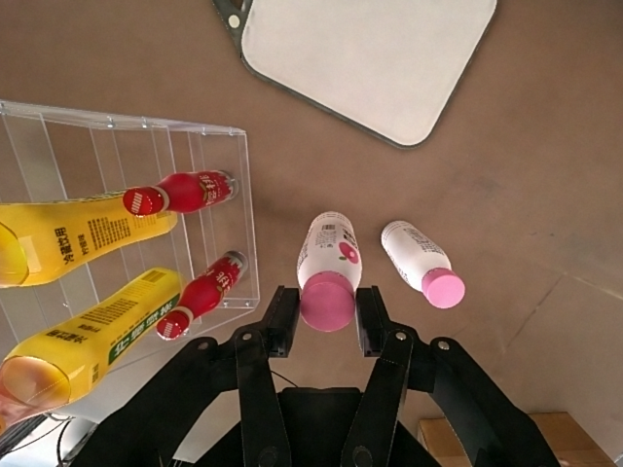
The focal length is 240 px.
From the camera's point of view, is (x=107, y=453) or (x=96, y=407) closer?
(x=107, y=453)

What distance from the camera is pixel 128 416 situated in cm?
8.5

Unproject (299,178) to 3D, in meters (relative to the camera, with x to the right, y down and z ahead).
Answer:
(-0.015, -0.093, 0.406)

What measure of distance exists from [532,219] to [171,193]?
553 mm

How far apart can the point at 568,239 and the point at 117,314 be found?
0.693 meters

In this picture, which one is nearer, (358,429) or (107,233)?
(358,429)

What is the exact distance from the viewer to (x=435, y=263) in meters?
0.249

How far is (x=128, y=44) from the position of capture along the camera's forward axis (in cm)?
37.8

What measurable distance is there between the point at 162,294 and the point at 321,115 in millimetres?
344

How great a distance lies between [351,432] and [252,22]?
455 millimetres

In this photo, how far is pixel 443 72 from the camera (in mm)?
328

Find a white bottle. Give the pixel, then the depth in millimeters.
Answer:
(413, 249), 280 millimeters

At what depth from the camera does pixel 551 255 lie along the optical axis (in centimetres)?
39.5

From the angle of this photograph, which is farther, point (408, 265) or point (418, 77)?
point (418, 77)

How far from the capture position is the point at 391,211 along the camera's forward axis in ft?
1.328

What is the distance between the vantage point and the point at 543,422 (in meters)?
0.478

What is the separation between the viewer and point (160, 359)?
54.7cm

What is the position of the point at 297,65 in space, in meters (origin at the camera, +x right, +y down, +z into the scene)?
(-0.016, -0.245, 0.349)
